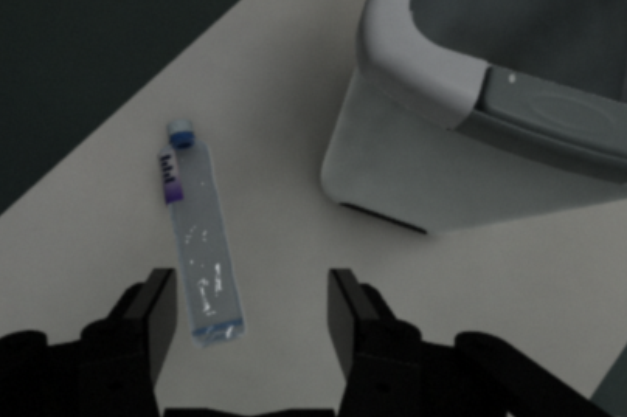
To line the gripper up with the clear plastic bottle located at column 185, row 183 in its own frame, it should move 2.9 in to the left and 0.9 in down.
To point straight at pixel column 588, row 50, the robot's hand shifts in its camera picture up.
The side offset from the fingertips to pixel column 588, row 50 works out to 10.5 in to the right.
